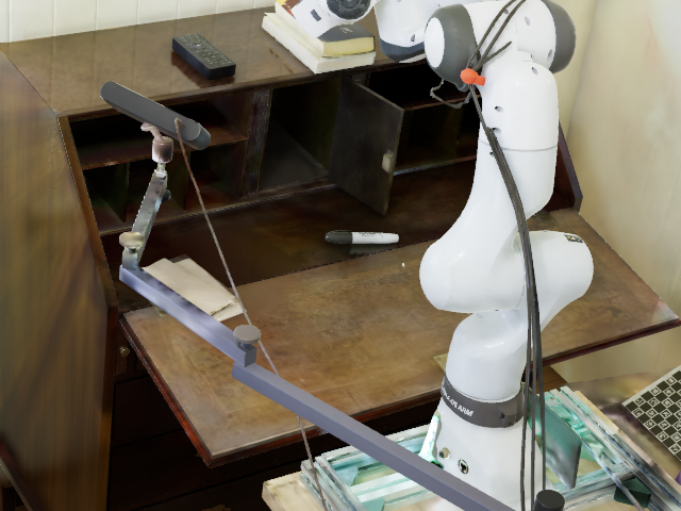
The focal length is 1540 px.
When the spot at pixel [547, 128] and the small cabinet door @ [359, 133] are compared by camera distance, the farther is the small cabinet door @ [359, 133].
In this image, the depth of the spot at pixel [116, 273] is roughly 2.6 m.
In camera coordinates, the spot at pixel [396, 226] has a depth of 2.9 m.
distance from the small cabinet door @ [359, 133] to the remote control @ [187, 44] is roughly 0.4 m
In this image, the depth of the remote control @ [187, 44] is roughly 2.8 m.
The distance between the lens and the spot at pixel [210, 55] is 2.7 m.
The spot at pixel [437, 299] sits 2.1 m from the camera.
